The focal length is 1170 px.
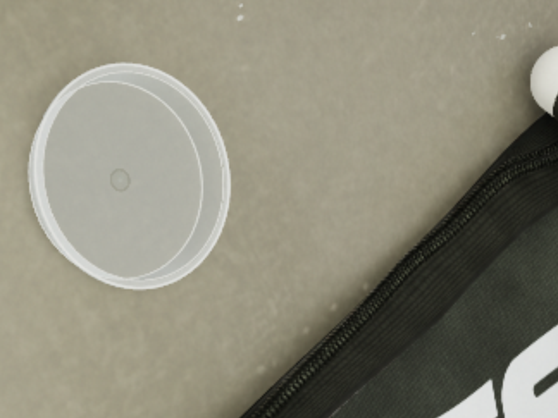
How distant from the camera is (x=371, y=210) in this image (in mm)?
407

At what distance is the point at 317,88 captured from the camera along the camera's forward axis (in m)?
0.397

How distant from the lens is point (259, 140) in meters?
0.380

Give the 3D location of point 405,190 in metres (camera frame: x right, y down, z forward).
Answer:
(0.045, -0.007, 0.418)

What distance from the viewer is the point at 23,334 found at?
1.057 ft

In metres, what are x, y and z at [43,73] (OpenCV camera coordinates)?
(-0.067, -0.039, 0.335)

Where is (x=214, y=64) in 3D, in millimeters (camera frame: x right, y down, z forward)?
(-20, -45, 372)

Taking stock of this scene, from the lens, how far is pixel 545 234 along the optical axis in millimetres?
444

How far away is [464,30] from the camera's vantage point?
1.457 feet

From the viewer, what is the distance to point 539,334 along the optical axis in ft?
1.427

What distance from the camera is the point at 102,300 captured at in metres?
0.339

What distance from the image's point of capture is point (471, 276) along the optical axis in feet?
1.373
